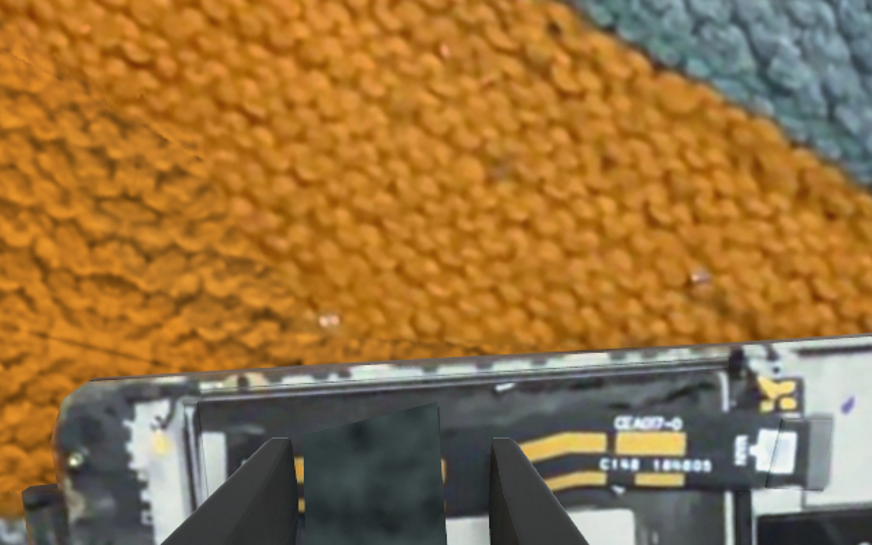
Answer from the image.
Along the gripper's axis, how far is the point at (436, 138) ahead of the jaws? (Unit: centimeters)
Still 2.5 cm.

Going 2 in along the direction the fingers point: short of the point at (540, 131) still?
No.

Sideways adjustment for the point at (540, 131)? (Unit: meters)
Around 0.022 m right.

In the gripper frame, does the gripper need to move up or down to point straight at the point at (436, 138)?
The gripper should go up.

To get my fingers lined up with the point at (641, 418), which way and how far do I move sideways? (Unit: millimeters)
37 mm right, more or less.

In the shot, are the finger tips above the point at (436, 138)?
No.

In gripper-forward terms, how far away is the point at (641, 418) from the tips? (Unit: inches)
Something like 0.2 in.

